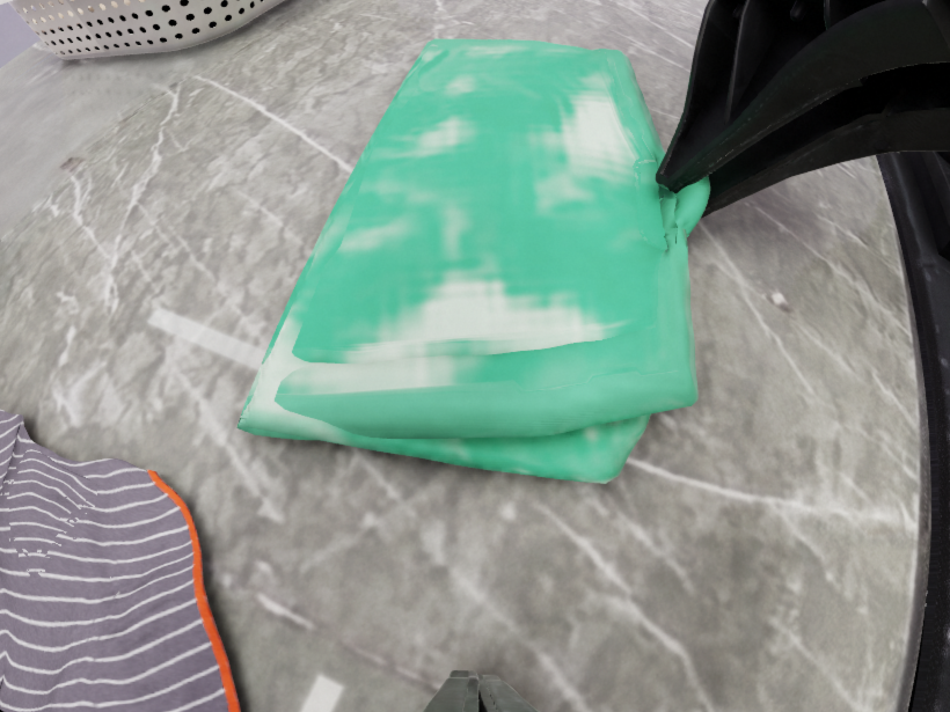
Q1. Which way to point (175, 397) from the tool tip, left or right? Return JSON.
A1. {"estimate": "left"}

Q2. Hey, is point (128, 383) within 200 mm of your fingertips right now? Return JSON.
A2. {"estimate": true}

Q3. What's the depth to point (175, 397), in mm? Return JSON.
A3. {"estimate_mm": 164}

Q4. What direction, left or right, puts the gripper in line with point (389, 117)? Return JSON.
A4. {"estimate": "left"}

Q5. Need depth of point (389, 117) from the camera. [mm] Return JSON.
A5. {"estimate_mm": 222}

